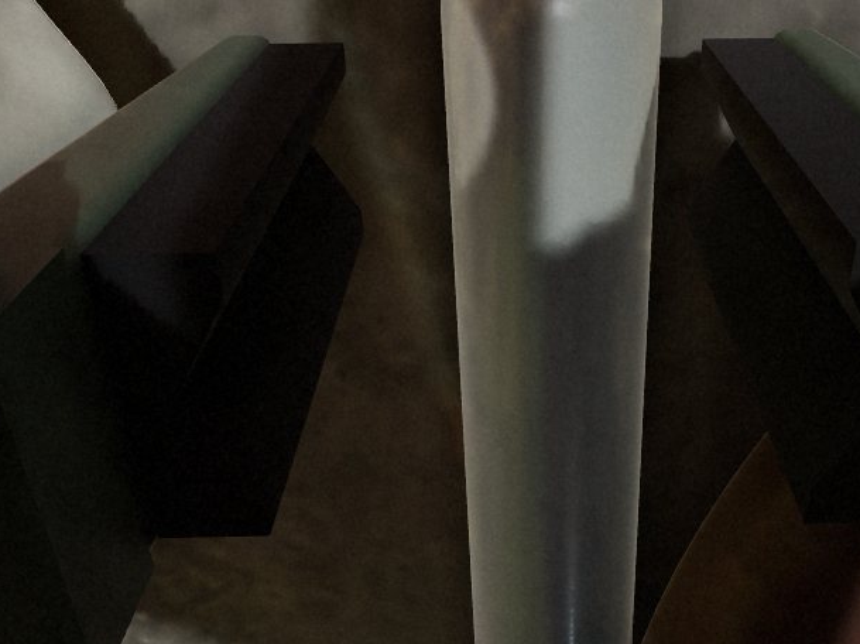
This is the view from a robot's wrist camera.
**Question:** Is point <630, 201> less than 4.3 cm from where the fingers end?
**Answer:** Yes.

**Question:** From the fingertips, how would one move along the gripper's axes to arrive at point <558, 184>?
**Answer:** 0.4 cm to the right, then 0.7 cm down, then 0.6 cm forward.

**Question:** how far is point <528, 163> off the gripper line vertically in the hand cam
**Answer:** 0.5 cm down.

